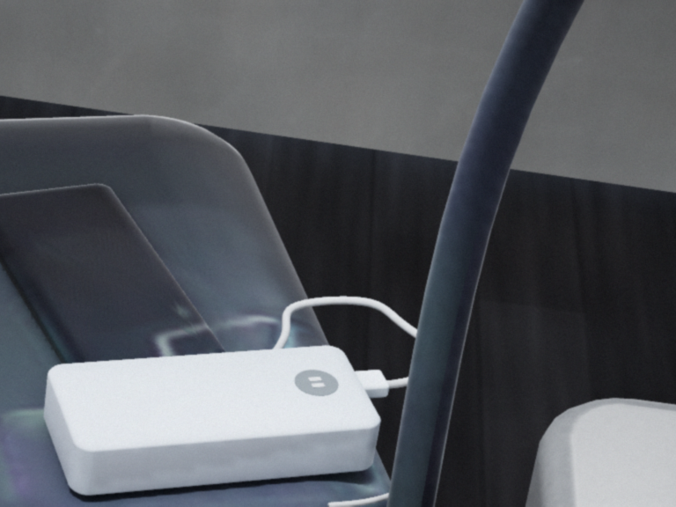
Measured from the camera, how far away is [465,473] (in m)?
1.852

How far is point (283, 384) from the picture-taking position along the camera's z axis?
1130 millimetres

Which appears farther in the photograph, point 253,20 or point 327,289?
point 253,20

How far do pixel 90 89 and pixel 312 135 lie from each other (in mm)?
211

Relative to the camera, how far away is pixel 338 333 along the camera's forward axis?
6.538 feet

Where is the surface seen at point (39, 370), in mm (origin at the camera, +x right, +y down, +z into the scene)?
(-144, 56, 1163)

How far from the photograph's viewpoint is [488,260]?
2.124 metres

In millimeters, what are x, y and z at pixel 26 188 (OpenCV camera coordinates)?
(-168, -35, 1303)

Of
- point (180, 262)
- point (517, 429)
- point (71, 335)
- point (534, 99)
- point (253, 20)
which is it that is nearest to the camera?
point (534, 99)

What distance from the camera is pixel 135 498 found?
3.583 feet

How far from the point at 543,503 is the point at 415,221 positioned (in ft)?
2.527

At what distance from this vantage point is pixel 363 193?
86.35 inches

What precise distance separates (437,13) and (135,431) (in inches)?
45.68

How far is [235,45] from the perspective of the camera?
221.5cm

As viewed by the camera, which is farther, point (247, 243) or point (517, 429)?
point (517, 429)

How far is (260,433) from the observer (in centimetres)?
109.7

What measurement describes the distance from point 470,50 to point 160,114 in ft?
0.977
